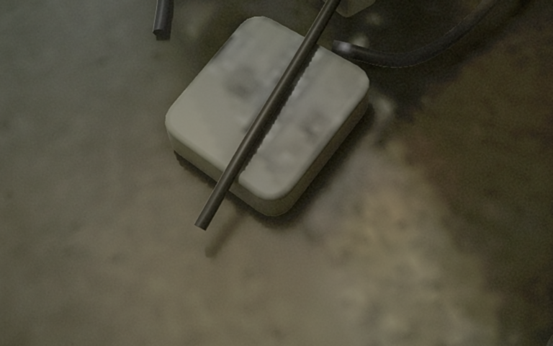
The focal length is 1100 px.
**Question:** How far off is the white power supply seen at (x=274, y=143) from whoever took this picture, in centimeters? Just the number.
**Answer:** 54.3

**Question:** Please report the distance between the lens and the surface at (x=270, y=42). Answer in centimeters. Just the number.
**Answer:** 56.6

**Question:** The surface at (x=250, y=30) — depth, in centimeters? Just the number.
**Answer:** 57.0

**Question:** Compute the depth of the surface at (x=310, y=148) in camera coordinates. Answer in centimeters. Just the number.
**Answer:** 54.1

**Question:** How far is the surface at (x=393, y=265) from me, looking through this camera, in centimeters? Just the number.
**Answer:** 54.1

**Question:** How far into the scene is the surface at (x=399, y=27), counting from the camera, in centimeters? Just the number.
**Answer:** 59.6

